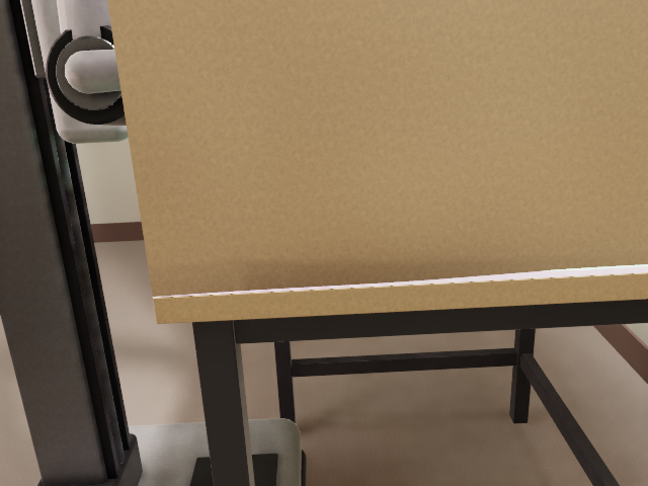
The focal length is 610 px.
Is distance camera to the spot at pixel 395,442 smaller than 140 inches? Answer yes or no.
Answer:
Yes
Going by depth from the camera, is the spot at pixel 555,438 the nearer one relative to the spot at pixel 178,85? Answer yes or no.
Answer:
No
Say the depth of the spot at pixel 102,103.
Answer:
Roughly 21.3 inches
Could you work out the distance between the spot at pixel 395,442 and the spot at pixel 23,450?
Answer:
Roughly 35.2 inches
